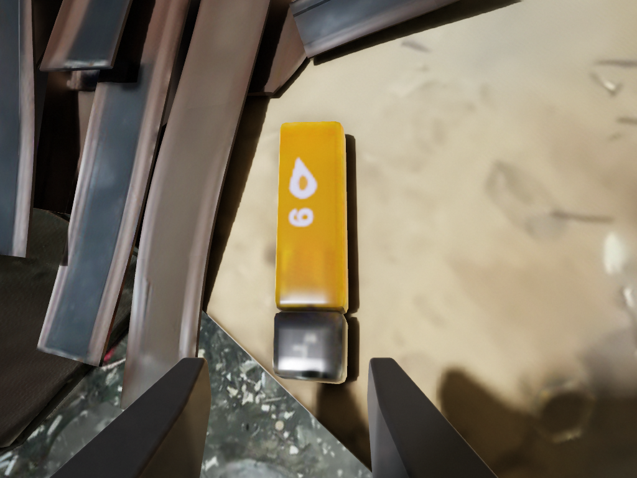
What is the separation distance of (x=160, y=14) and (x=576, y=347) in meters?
0.160

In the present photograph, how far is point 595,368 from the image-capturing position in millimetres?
133

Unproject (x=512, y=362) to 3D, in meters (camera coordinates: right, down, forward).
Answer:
(0.051, 0.033, 0.137)

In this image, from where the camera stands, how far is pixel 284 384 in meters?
0.144

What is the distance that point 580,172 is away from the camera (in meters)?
0.151

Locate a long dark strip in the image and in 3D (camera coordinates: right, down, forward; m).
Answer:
[78,40], at (-0.075, -0.061, 0.161)

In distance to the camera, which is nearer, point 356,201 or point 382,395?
point 382,395

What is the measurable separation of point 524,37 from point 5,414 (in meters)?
0.675

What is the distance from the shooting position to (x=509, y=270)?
14.5 cm

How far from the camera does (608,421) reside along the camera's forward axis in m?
0.129

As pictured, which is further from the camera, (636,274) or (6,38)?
(6,38)

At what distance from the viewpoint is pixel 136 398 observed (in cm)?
15.8

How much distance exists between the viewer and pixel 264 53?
6.98 inches

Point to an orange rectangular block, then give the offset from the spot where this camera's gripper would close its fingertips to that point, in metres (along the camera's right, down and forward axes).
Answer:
(321, 284), offset (0.006, -0.014, 0.045)

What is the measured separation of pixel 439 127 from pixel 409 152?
0.042 feet

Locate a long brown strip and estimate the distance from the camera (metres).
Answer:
(216, 117), 0.161 metres

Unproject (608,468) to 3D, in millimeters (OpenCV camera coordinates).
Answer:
(70, 56, 125)

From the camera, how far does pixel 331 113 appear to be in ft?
0.559

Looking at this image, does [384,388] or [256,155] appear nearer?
[384,388]

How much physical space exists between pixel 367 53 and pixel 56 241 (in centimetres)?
41.2
